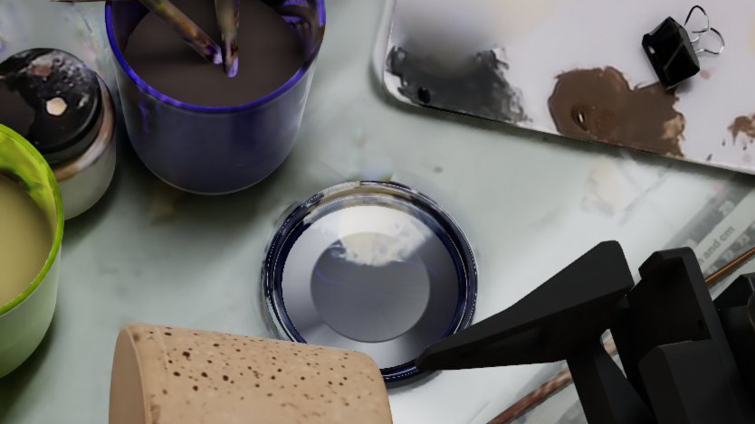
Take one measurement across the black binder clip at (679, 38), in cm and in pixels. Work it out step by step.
Physical size: about 2.8 cm
Edge pixels: (667, 17), (698, 72)
Size in the image = sqrt((698 - 667)^2 + (72 - 17)^2) = 63 px
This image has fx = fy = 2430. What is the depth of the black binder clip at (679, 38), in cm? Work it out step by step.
Depth = focal length * physical size / size in the image = 2430 * 2.8 / 63 = 108.0 cm
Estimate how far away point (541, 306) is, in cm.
85.3
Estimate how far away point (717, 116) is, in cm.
105.1
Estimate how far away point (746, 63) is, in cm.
106.3
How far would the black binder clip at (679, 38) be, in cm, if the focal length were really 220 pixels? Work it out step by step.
Depth = focal length * physical size / size in the image = 220 * 2.8 / 63 = 9.8 cm
